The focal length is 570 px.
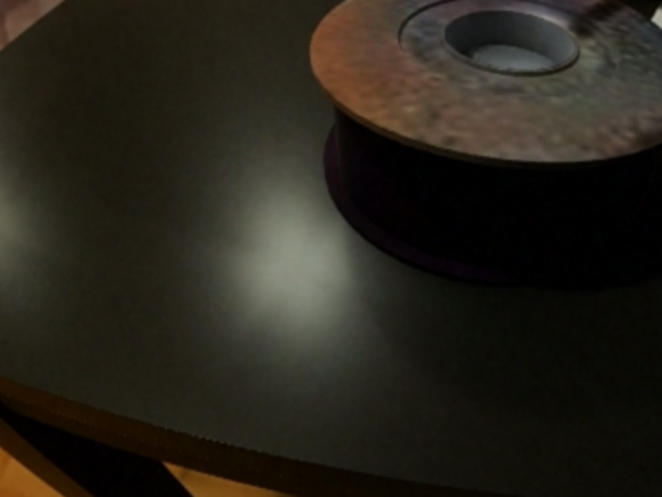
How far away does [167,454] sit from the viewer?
0.26 metres

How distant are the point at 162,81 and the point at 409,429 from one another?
0.25 m

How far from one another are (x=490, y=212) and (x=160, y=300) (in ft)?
0.40

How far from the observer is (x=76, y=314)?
8.01 inches

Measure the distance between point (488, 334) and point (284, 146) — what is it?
5.21 inches

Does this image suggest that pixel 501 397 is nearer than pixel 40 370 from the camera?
Yes

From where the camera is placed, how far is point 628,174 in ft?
0.57

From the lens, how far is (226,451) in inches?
6.73

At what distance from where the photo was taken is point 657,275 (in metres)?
0.19

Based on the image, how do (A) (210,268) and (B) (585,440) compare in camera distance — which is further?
(A) (210,268)

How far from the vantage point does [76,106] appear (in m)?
0.31

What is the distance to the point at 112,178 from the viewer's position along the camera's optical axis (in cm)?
25.9

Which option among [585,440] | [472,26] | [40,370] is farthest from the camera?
[472,26]

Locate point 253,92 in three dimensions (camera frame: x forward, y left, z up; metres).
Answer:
(0.298, 0.042, 0.084)

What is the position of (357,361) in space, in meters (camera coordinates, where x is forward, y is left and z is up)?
(0.181, -0.008, -0.036)

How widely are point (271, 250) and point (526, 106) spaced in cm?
10.7

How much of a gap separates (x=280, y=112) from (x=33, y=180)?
133 mm

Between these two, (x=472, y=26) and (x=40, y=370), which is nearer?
(x=40, y=370)

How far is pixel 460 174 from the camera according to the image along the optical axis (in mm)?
173

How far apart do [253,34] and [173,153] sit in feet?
0.41

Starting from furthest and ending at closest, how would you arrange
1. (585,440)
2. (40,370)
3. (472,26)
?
(472,26) > (40,370) > (585,440)

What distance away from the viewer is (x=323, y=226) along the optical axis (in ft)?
0.73

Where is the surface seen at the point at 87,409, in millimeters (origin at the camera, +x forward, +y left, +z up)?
(182, 86, -55)
